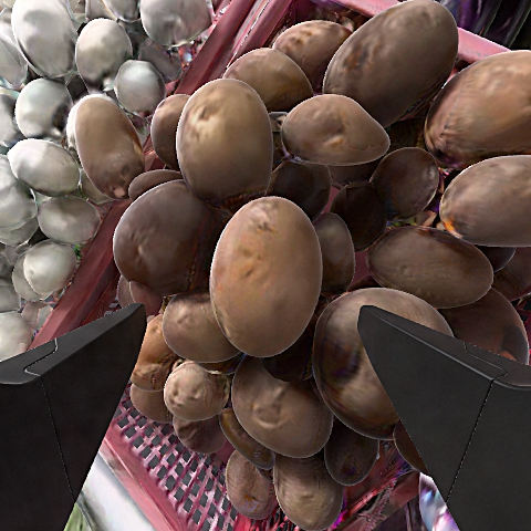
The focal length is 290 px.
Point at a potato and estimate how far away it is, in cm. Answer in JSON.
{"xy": [281, 305], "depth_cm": 14.6}
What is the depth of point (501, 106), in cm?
14.3
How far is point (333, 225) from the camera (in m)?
0.19
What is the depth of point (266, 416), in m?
0.18
